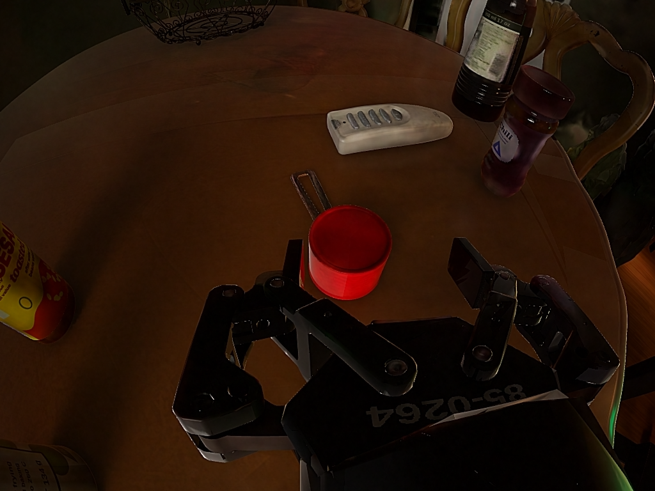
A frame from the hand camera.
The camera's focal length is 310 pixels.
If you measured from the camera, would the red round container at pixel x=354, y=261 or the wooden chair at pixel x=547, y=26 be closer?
The red round container.

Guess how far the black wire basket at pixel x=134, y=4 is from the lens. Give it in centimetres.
37.7 centimetres.

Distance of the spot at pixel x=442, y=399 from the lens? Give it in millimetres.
68 millimetres.

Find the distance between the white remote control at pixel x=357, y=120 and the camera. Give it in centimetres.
27.0 centimetres.

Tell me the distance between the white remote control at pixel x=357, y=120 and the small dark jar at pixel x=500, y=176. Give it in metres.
0.139 metres.

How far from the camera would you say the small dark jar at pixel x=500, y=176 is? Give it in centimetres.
23.7 centimetres.

